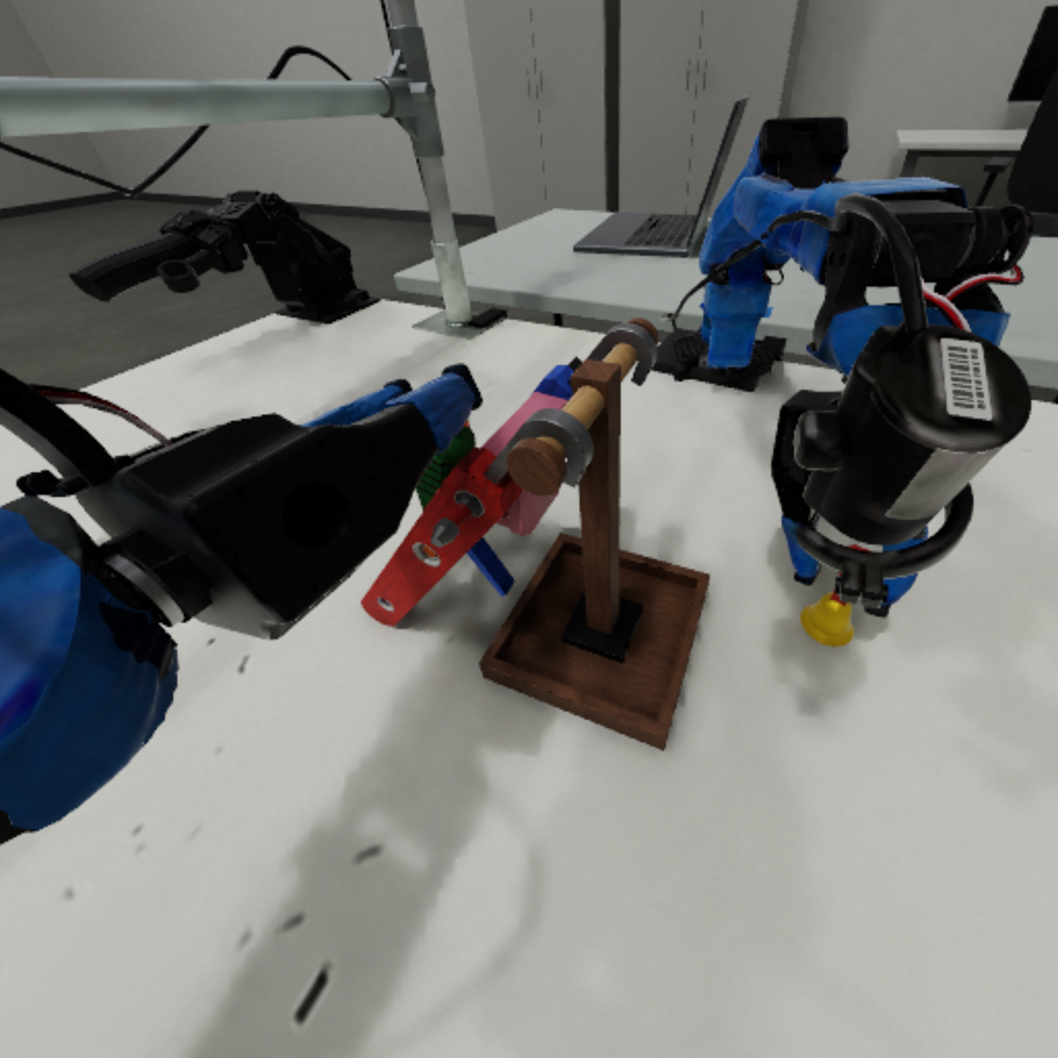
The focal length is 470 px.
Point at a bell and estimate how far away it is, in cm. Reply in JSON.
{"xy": [821, 615], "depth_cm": 26.1}
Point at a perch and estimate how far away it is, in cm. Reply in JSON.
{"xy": [623, 644], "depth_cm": 25.5}
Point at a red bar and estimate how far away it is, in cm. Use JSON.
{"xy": [409, 588], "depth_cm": 23.7}
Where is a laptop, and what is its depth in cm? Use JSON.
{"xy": [673, 238], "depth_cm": 91.2}
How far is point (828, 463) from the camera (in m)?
0.126
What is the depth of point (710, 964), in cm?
16.9
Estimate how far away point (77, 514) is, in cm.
36.8
